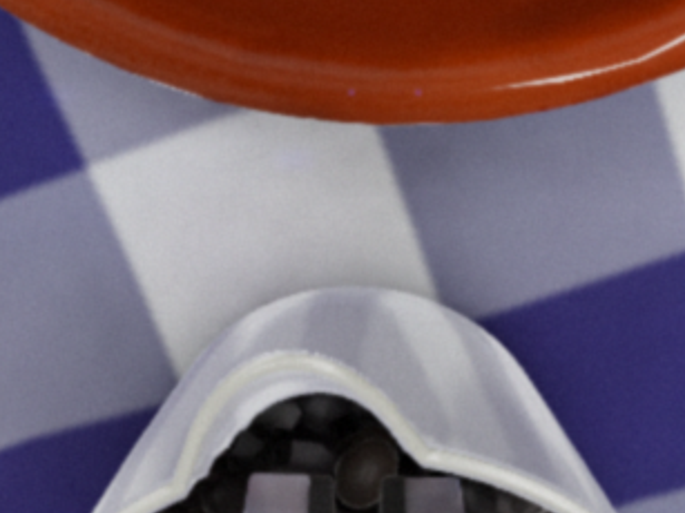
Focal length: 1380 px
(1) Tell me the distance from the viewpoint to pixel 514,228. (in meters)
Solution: Around 0.217 m.
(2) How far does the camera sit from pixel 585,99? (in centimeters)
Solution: Around 15.5 cm.
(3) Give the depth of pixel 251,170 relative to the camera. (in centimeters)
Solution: Around 21.6 cm.
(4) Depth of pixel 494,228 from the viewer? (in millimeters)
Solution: Around 217 mm.
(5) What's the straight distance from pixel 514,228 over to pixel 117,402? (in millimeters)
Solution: Around 71 mm.
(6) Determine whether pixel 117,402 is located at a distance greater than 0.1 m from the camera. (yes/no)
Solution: Yes.
